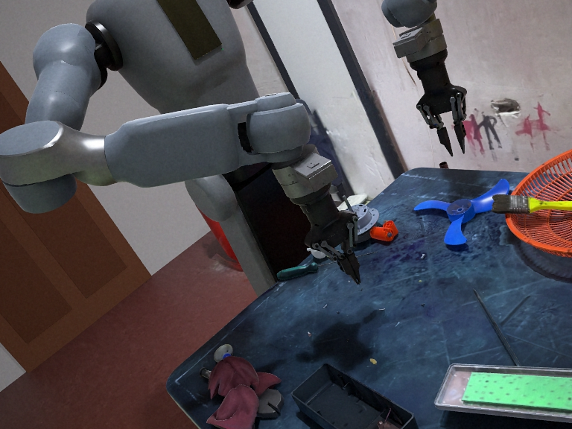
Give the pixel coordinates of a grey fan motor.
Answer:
(363,231)

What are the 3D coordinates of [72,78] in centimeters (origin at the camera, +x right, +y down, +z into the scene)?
(-36.6, -23.3, 91.6)

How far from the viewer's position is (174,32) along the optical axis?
1025 millimetres

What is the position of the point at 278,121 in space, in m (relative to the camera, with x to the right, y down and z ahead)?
(-0.011, -0.130, 0.744)

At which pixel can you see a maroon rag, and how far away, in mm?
[236, 409], 807 mm

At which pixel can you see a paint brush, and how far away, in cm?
(509, 202), 89.9 cm

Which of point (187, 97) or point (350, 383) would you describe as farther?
point (187, 97)

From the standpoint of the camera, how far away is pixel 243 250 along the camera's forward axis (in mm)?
1308

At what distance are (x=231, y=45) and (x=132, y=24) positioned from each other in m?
0.20

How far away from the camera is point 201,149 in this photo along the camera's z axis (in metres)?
0.75

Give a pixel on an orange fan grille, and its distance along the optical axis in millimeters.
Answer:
(550, 234), 858 millimeters

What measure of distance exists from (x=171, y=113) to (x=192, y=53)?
31.8 centimetres

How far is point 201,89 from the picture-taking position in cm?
106.9

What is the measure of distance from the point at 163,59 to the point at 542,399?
843 millimetres

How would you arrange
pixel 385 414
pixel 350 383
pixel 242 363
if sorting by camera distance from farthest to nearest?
1. pixel 242 363
2. pixel 350 383
3. pixel 385 414

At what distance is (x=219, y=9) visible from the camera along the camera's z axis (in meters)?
1.08

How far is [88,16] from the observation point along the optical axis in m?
1.06

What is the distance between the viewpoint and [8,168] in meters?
0.72

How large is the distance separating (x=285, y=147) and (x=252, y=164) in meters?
0.45

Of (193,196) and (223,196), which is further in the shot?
(193,196)

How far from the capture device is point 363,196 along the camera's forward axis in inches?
107.09
